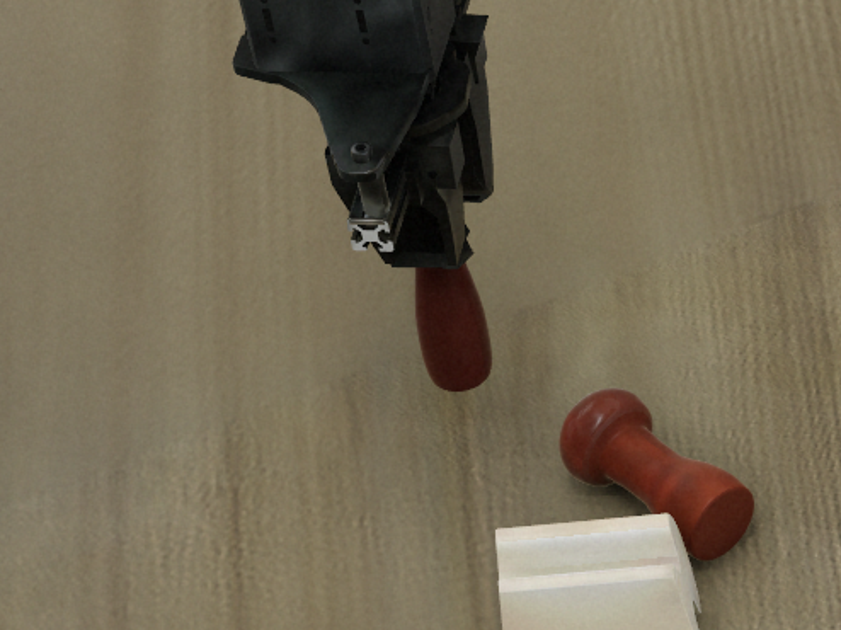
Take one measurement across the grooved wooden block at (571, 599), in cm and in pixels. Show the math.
True size ≈ 5.4 cm
Endpoints: (500, 606), (696, 588)
Size in the image = √((696 − 500)² + (606 − 588)²) = 197 px
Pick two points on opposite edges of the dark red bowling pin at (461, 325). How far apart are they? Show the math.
True size ≈ 1.8 cm
Endpoints: (417, 333), (486, 321)
Size in the image = √((486 − 417)² + (333 − 321)²) = 70 px
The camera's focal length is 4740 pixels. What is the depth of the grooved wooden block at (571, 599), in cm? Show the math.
Distance = focal length × true size / size in the image = 4740 × 5.4 / 197 = 129.9 cm
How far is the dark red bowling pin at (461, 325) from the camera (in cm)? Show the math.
Distance = focal length × true size / size in the image = 4740 × 1.8 / 70 = 121.9 cm
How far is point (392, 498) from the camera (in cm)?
130.5
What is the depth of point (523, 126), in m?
1.41
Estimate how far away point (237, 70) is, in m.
1.19
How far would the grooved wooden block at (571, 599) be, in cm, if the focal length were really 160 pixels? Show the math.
Distance = focal length × true size / size in the image = 160 × 5.4 / 197 = 4.4 cm
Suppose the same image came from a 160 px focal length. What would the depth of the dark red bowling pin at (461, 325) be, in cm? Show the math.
Distance = focal length × true size / size in the image = 160 × 1.8 / 70 = 4.1 cm
